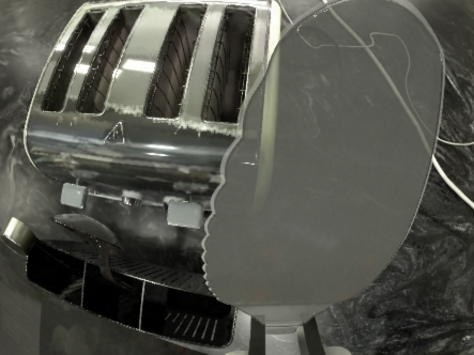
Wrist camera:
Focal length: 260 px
### To aim the TCP right at the black spoon located at (77, 221), is that up or down in the image?
Up.

### If the gripper moves 10 mm in the direction it points, is it still short of the black spoon located at (77, 221), or not? True or false?
True.

### Which way should I jog the tool to line it up with the black spoon located at (77, 221), left or right?
Left.

### In the image from the wrist camera, what shift lines the gripper up on the short silver cylinder located at (15, 229)?
Left by 263 mm and up by 14 mm.

